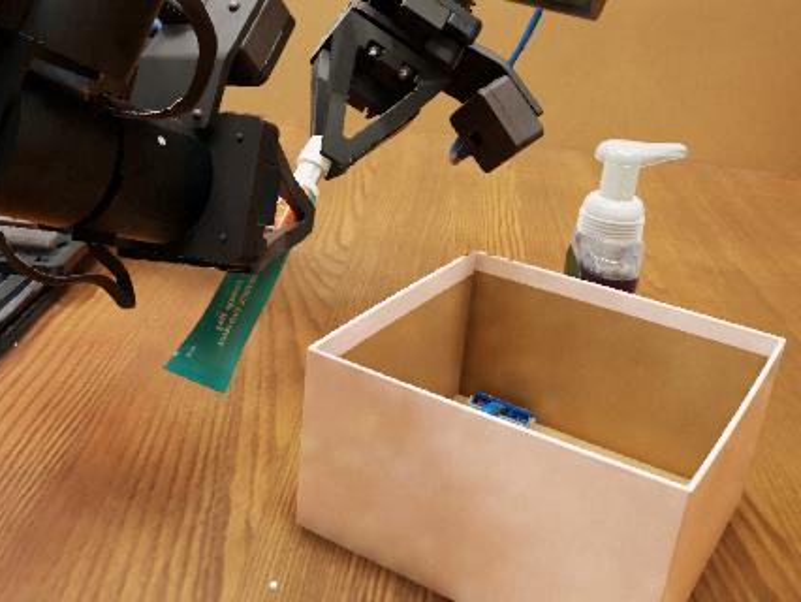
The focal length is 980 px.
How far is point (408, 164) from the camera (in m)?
1.173
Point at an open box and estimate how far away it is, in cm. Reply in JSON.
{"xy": [463, 484], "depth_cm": 44.3}
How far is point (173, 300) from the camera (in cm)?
76.6
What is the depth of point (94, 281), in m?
0.406
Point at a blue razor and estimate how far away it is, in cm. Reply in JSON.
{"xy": [497, 405], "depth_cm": 60.8}
